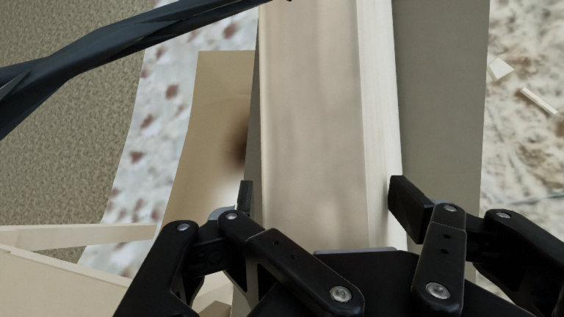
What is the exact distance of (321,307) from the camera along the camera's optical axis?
70 millimetres

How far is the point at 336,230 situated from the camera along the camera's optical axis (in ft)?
0.401

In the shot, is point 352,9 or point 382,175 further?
point 382,175

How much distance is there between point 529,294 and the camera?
9.8 cm

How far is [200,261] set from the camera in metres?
0.108

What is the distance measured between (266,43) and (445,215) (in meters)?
0.116

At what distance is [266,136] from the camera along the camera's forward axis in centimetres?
14.3

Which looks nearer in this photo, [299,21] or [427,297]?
[427,297]

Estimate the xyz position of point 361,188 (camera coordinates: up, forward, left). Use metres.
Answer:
(-0.013, 0.118, -0.034)

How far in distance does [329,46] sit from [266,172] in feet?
0.220

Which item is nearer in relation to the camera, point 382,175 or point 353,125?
point 353,125

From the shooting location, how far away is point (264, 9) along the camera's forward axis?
0.486ft

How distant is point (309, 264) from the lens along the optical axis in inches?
3.22

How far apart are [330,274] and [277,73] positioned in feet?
0.329

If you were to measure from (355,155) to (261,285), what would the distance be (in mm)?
64

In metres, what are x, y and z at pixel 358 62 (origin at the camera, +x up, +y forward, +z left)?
(0.042, 0.122, -0.034)

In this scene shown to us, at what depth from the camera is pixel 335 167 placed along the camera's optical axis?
0.124 m
